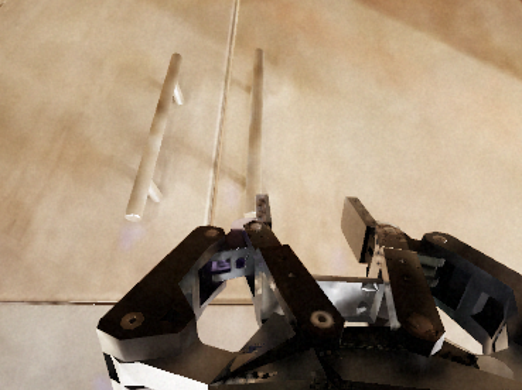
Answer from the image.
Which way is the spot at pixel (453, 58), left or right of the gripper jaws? Right
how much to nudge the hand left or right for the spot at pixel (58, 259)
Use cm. Left: 19.2 centimeters
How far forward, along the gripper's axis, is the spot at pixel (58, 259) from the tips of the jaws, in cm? About 4.3 centimeters
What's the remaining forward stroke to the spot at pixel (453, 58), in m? About 0.218 meters
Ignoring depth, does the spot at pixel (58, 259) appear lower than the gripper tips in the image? Yes
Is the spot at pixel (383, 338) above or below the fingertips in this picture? Below
